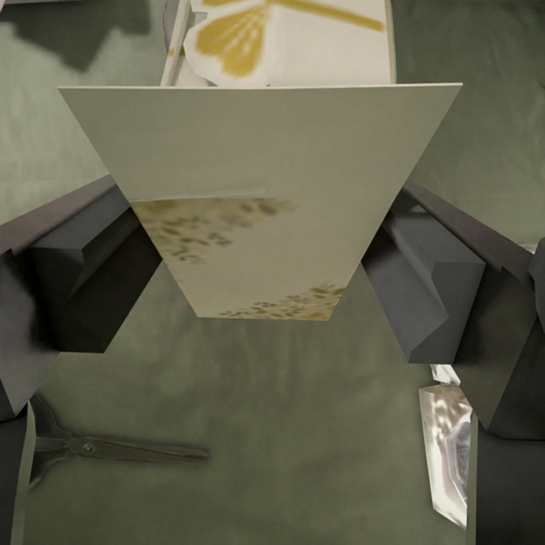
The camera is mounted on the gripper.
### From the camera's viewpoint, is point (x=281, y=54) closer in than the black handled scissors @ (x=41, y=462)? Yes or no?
yes

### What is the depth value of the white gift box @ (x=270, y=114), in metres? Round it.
0.05 metres

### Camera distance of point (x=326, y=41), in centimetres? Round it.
8 centimetres

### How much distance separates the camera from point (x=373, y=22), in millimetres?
84 millimetres

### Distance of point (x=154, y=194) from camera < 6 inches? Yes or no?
yes

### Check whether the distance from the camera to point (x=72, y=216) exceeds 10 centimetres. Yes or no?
no

